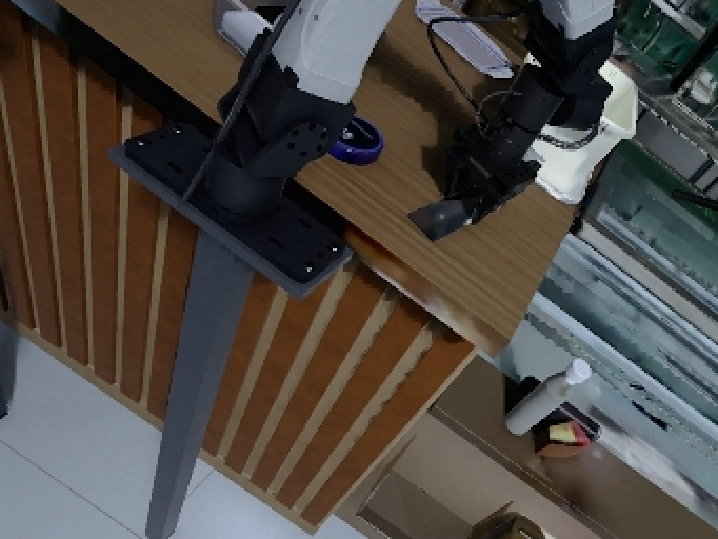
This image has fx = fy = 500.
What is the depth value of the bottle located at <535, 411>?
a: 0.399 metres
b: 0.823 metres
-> b
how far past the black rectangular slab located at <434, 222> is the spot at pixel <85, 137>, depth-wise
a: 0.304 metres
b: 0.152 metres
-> a
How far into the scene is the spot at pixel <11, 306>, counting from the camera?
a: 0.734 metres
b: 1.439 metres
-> b
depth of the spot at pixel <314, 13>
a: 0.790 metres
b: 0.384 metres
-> b
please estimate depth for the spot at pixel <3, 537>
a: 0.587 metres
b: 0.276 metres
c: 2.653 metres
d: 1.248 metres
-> d
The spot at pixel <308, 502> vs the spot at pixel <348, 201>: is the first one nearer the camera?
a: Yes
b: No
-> b
